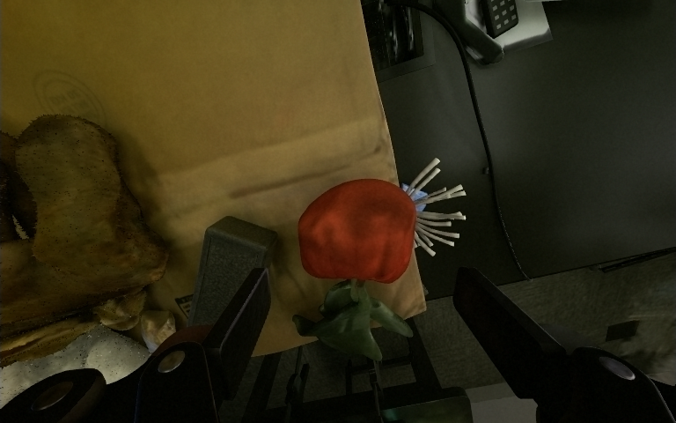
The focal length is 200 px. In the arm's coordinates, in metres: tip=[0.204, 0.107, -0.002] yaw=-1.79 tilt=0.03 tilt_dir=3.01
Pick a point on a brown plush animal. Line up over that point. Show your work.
Brown plush animal: at (40, 275)
Spot straight below the gripper: (350, 216)
Offset right in the picture: about -0.202 m
Offset up in the picture: about -0.019 m
Picture right, in the arm's axes = (cos(yaw), sin(yaw)) = (cos(-1.79), sin(-1.79)) = (-0.217, -0.976)
Picture up, in the arm's axes = (-sin(yaw), cos(yaw)) = (0.976, -0.217)
Move = offset right * picture right + offset up * picture up = -0.202 * (-0.217, -0.976) + (-0.019) * (0.976, -0.217) = (0.025, 0.201) m
Target = tip + move = (0.204, 0.107) + (0.025, 0.201) = (0.229, 0.308) m
Distance to move = sqrt(0.025^2 + 0.201^2) = 0.203 m
Lined up before moving (within 0.02 m)? 0.203 >= 0.02, so no
